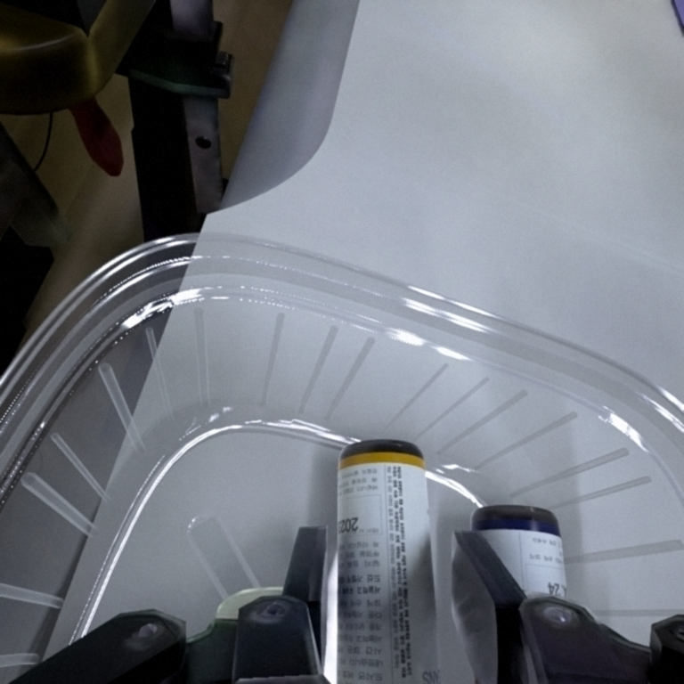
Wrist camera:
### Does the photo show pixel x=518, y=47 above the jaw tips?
Yep.

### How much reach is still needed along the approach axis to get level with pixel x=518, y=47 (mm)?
Approx. 169 millimetres.

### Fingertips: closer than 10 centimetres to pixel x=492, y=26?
Nope.

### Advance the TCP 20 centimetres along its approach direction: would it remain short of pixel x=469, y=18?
Nope.

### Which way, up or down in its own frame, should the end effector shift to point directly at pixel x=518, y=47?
Up.

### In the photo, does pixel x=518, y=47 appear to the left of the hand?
Nope.

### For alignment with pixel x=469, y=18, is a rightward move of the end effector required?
Yep.

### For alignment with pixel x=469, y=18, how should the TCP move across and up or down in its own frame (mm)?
63 millimetres right; 239 millimetres up.

